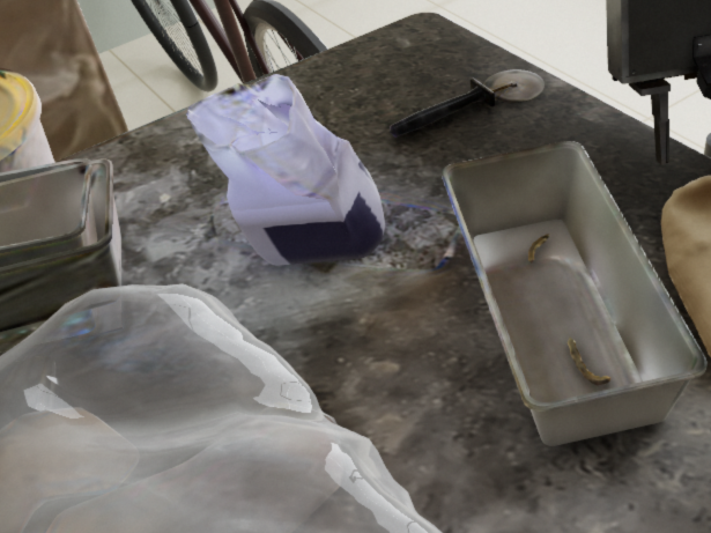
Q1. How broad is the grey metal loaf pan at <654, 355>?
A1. Close to 13.6cm.

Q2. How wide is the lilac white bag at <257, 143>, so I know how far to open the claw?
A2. I'd estimate 12.9cm.

